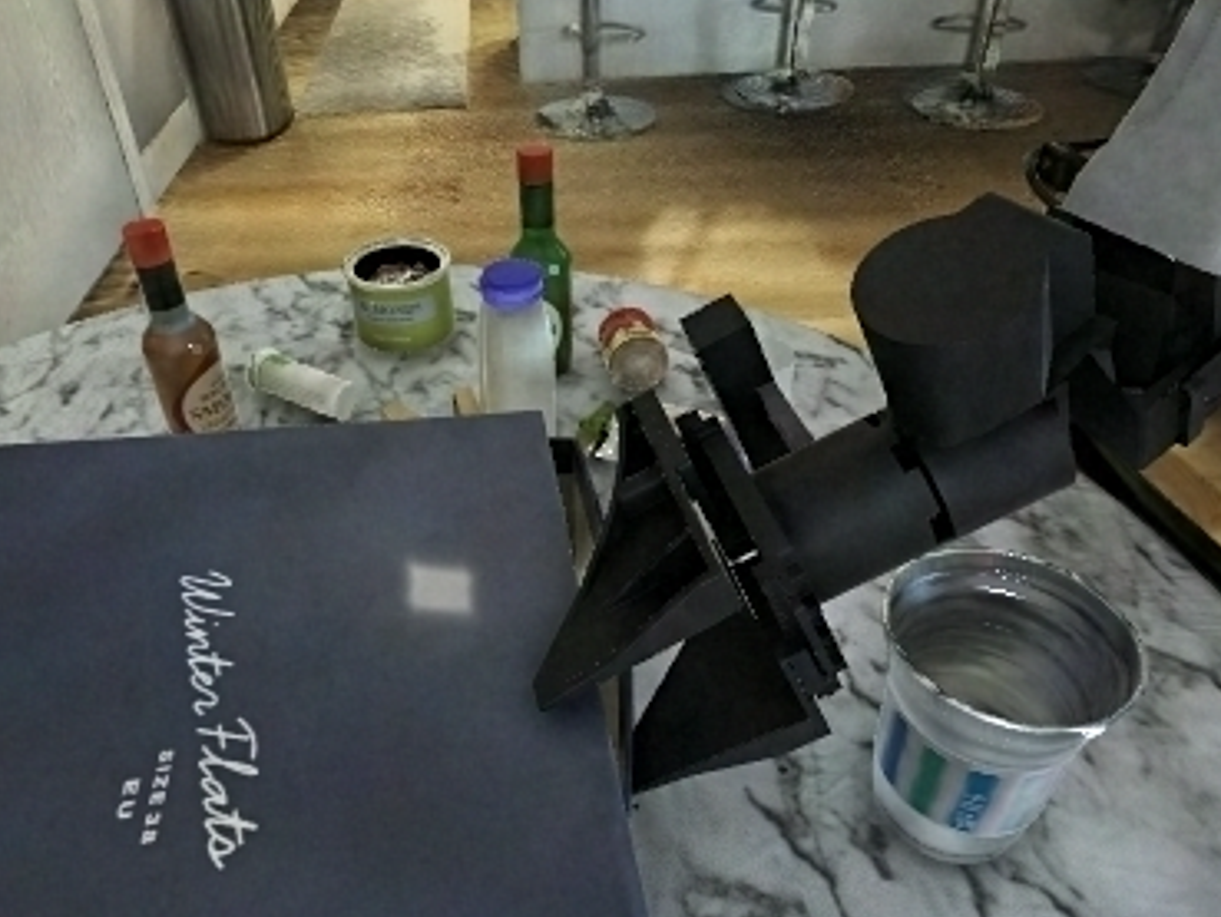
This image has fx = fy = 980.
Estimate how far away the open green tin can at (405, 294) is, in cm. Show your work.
Real size ~ 7.8 cm
Edges: (351, 300), (449, 290)
Size in the image = sqrt((449 - 351)**2 + (300 - 290)**2) = 99 px
Distance from the camera = focal length * real size / size in the image = 980 * 7.8 / 99 = 77.2 cm
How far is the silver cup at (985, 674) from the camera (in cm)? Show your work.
Real size ~ 13.6 cm
Edges: (874, 800), (1072, 576)
Size in the image = sqrt((1072 - 874)**2 + (800 - 576)**2) = 299 px
Distance from the camera = focal length * real size / size in the image = 980 * 13.6 / 299 = 44.6 cm
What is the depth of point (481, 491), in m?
0.437
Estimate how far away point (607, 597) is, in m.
0.348
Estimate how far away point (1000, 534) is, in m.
0.606
